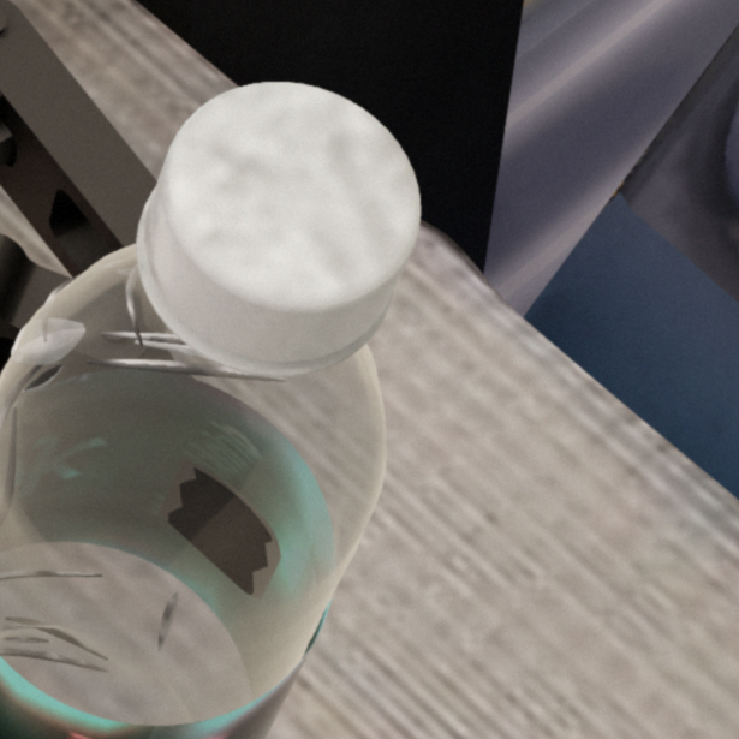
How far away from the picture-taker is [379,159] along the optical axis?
0.446 meters

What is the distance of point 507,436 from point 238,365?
417 millimetres

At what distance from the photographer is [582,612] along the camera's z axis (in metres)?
0.838

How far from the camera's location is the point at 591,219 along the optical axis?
1.325 m

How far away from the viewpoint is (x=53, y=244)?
60.6 cm

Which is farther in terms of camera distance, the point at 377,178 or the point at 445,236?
the point at 445,236

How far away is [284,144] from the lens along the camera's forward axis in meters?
0.444

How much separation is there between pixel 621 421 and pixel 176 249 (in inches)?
17.19

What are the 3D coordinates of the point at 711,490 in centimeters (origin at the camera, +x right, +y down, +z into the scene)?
(8.1, 2.9, 85.7)

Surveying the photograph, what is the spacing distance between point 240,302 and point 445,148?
2.375 ft

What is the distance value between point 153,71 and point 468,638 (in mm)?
176

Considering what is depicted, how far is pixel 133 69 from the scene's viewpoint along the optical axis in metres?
0.912

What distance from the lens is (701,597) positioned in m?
0.841

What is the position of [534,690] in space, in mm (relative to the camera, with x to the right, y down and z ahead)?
(38, 73, 827)

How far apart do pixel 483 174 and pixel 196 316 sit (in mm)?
755

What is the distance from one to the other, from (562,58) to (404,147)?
8.65 inches

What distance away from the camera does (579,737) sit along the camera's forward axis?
821 mm

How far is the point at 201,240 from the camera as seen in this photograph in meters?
0.435

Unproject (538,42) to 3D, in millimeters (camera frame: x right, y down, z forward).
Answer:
(63, -121, 1342)

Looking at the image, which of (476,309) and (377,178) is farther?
(476,309)

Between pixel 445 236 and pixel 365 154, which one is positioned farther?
pixel 445 236
